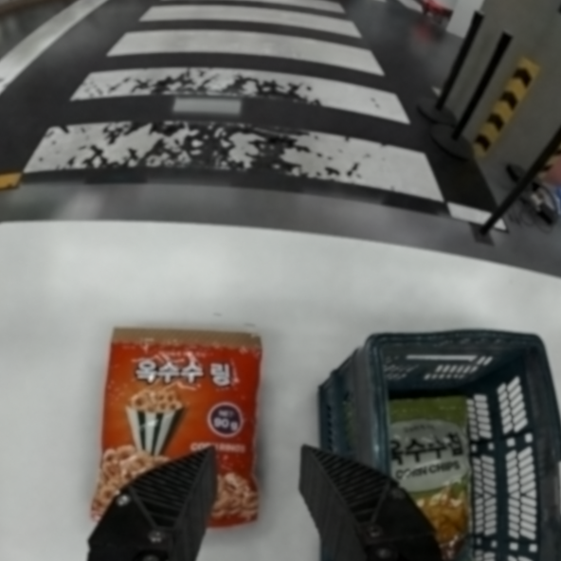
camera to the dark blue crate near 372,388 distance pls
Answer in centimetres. 22.5 cm
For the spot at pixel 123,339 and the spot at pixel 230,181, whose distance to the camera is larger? The spot at pixel 230,181
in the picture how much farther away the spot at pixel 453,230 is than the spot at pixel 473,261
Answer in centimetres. 112.6 cm
